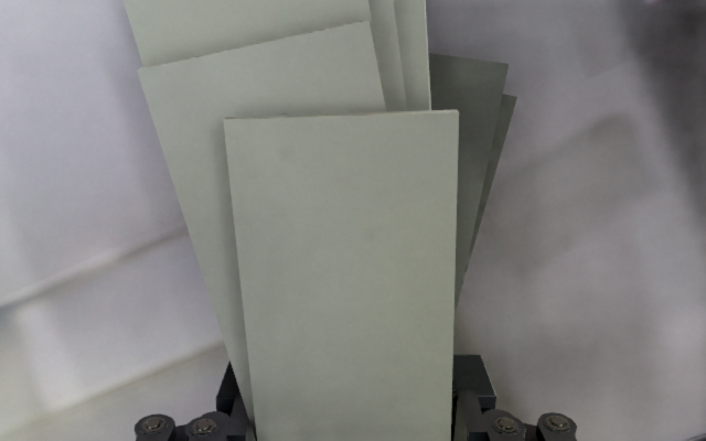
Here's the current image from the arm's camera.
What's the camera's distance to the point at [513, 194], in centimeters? 15.3 cm
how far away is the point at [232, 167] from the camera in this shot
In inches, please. 4.4 in
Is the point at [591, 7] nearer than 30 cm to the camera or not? yes
